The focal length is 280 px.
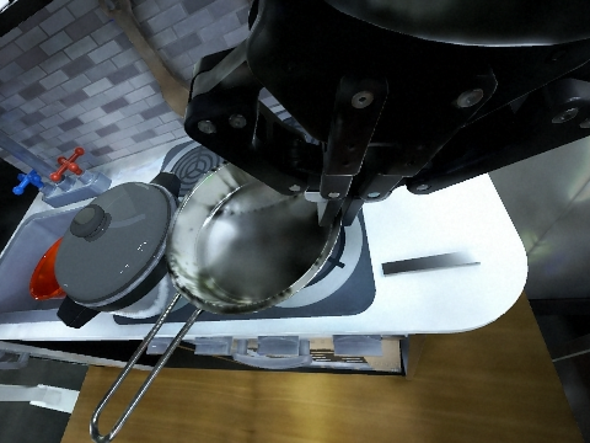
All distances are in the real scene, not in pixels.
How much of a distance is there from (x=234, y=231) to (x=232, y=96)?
0.14 metres

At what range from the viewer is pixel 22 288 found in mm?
395

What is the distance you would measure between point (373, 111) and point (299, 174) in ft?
0.14

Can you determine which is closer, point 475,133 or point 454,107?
point 454,107

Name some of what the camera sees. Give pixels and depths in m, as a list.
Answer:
- wooden utensil (175, 90): 0.326 m
- silver frying pan (237, 224): 0.206 m
- red cross-shaped tap knob (53, 177): 0.342 m
- dark grey pot lid (107, 257): 0.199 m
- grey strip (417, 267): 0.205 m

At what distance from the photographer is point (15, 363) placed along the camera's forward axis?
16.45 inches

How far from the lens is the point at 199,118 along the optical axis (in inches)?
3.12

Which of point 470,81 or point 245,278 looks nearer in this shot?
point 470,81

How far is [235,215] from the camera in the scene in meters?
0.21

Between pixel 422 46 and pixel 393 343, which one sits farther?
pixel 393 343

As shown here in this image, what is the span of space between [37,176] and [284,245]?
0.42 metres

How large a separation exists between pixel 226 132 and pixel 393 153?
0.06m

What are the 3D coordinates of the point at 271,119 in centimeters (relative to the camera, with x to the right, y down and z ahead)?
(-1.1, -4.0, 11.0)

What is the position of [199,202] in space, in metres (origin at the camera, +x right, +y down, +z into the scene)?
(-0.076, -0.015, 0.208)

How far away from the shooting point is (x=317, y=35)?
0.06m

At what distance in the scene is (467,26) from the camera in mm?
38

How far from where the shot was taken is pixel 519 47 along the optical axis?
0.07 m

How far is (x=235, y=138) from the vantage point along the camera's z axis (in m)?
0.09
